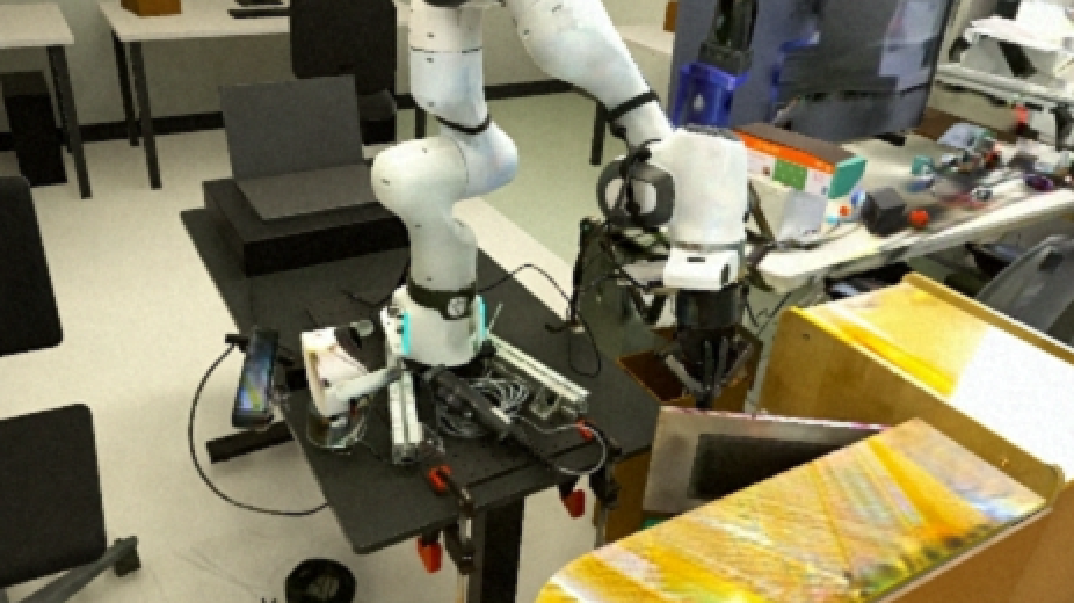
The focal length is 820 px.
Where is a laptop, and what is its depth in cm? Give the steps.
Location: (318, 147)
Endpoints: (229, 157), (361, 135)
Size in the image = sqrt((361 - 229)^2 + (157 - 135)^2) = 134 px
True size: about 32.9 cm
Depth = focal length * true size / size in the image = 820 * 32.9 / 134 = 201.3 cm
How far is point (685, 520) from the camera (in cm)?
82.3
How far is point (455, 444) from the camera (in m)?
1.289
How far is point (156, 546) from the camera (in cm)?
200.7
